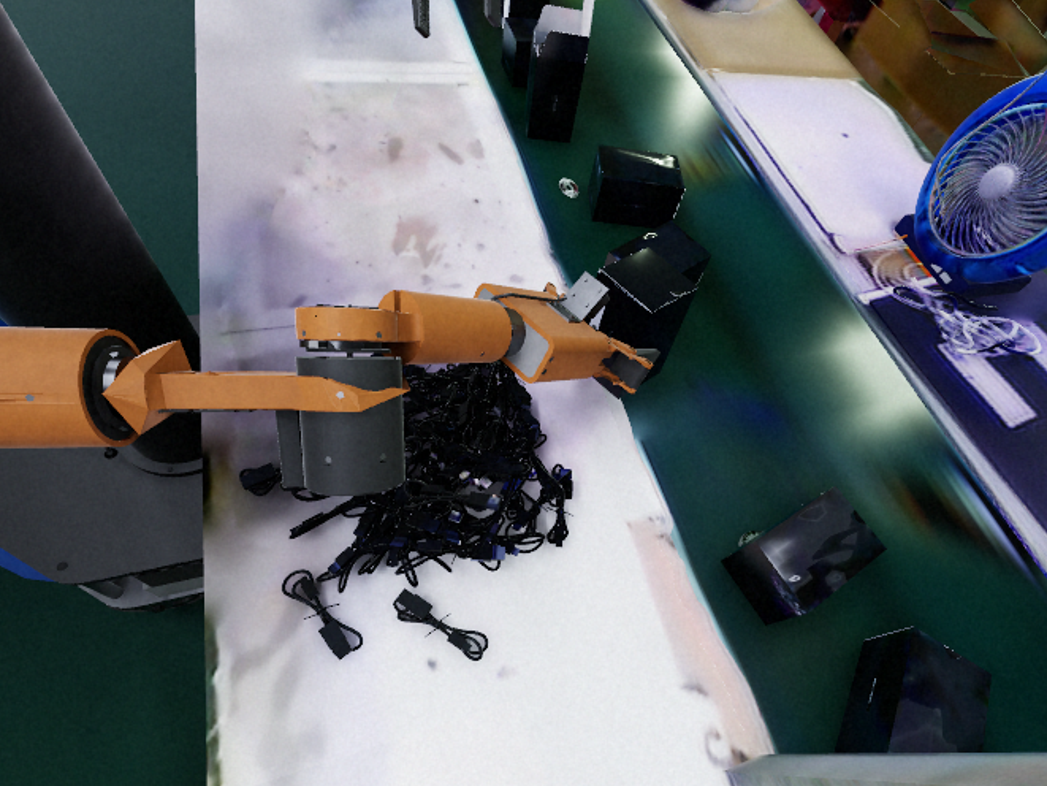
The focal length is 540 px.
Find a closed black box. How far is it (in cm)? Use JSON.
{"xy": [794, 571], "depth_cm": 47.3}
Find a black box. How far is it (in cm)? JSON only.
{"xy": [552, 84], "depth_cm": 76.9}
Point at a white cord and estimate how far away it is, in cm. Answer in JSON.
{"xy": [981, 331], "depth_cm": 76.6}
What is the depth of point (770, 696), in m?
0.487
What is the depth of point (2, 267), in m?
0.495
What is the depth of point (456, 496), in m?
0.476
